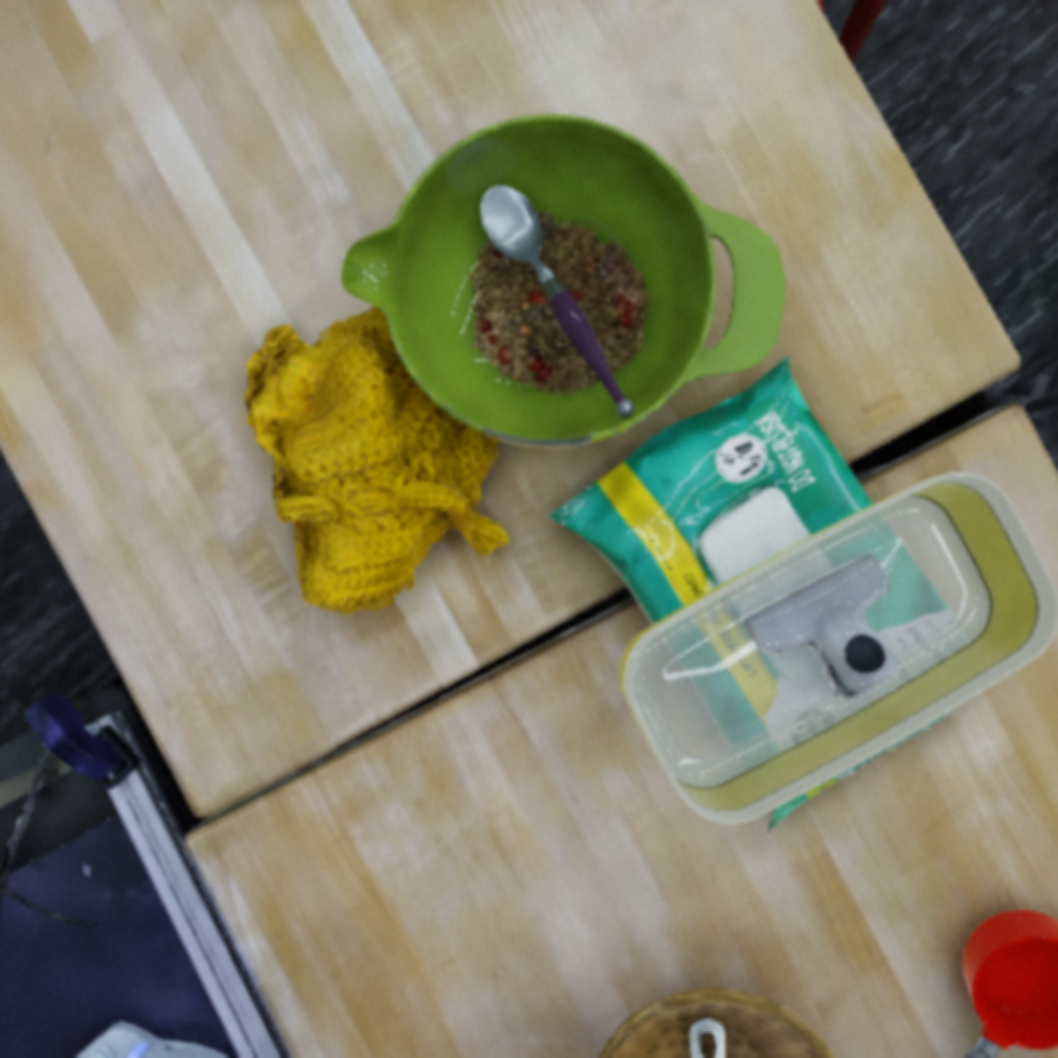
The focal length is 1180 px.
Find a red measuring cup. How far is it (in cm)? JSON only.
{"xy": [1026, 966], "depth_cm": 72.0}
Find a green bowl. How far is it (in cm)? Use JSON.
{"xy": [591, 192], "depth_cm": 72.2}
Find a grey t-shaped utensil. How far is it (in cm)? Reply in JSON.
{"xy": [834, 611], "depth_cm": 66.9}
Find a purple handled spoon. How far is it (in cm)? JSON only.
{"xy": [510, 236], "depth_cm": 72.0}
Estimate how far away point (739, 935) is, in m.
0.737
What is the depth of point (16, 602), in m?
1.744
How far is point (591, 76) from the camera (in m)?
0.752
